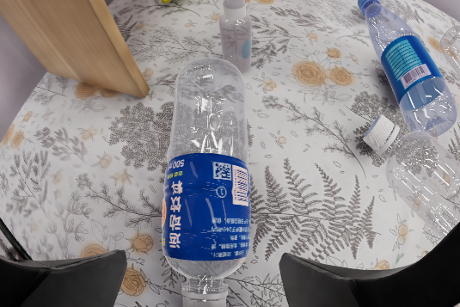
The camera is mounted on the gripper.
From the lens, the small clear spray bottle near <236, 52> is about 23.0 centimeters away.
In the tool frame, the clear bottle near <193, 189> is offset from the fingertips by 0.5 centimeters to the left, 1.7 centimeters up and 3.3 centimeters forward.
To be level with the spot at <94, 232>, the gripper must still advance 5.7 centimeters.
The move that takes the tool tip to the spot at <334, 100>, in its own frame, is 14.0 centimeters to the right, 4.7 centimeters up and 14.1 centimeters forward.
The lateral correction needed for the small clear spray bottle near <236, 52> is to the right.
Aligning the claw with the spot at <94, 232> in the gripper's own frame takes 10.9 centimeters to the left and 6.1 centimeters down.
